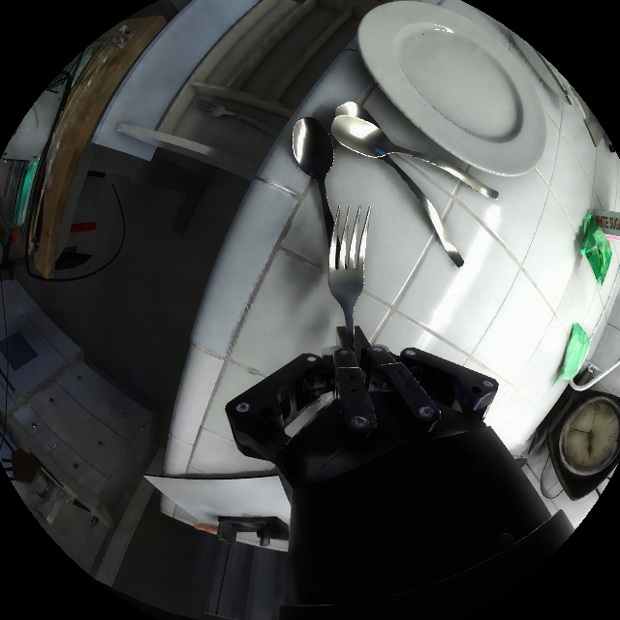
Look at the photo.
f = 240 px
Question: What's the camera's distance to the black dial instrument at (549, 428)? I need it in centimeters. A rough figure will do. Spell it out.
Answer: twenty-three centimetres

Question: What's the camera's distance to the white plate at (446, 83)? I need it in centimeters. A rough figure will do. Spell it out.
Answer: eleven centimetres

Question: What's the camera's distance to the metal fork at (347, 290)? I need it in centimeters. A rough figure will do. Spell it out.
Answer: sixteen centimetres

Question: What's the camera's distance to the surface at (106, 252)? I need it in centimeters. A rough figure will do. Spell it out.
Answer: one hundred six centimetres

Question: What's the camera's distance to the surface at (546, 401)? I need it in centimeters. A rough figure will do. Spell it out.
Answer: twenty-four centimetres

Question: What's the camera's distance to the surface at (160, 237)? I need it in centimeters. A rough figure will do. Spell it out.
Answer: one hundred five centimetres

